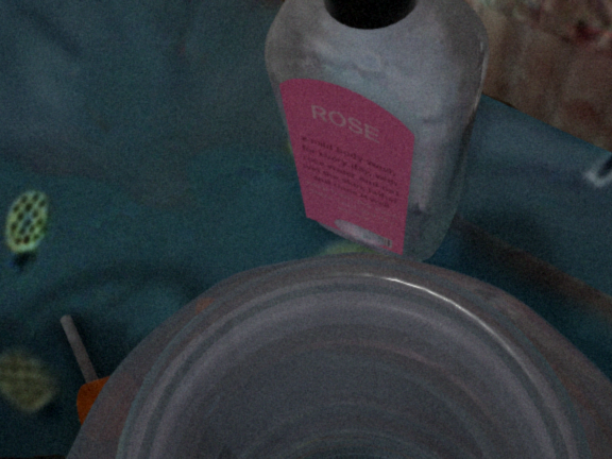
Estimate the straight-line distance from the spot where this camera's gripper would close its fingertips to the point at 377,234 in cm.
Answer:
24.5

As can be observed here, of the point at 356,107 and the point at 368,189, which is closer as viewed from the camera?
the point at 356,107

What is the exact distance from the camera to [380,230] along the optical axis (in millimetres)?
334

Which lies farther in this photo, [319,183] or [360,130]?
[319,183]

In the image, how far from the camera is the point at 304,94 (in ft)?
0.82

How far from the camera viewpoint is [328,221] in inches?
14.09

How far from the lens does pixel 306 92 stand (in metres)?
0.25

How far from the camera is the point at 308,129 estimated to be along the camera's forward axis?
27.3 centimetres

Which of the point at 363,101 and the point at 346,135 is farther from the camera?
the point at 346,135

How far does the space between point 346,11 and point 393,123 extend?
0.145 feet

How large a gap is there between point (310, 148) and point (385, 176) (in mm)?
34

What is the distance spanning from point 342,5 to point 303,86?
4.0 cm

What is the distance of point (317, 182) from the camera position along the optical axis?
0.32 meters

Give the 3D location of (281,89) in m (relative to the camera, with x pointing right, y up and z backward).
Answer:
(-0.009, 0.052, -0.255)

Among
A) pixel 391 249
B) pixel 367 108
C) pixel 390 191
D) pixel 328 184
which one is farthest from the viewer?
pixel 391 249

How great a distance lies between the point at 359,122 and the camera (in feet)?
0.82

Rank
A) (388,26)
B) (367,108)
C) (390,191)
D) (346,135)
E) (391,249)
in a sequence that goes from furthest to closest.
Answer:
1. (391,249)
2. (390,191)
3. (346,135)
4. (367,108)
5. (388,26)

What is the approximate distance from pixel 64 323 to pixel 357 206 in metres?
0.18

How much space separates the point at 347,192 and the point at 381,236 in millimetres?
40

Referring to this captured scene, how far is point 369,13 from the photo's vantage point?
210 mm

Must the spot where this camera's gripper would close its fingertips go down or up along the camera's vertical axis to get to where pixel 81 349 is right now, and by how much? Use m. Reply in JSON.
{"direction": "down", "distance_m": 0.027}

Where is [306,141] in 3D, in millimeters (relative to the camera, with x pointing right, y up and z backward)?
(0, 37, -284)

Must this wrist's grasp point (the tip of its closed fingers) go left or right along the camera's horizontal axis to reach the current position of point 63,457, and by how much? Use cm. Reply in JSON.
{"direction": "left", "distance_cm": 4.2}

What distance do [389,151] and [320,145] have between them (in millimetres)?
35

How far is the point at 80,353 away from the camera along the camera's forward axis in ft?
1.18

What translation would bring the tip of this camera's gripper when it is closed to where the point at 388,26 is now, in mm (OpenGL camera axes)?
(19, 101, -117)

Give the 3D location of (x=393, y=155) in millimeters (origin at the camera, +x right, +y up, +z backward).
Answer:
(33, 28, -259)
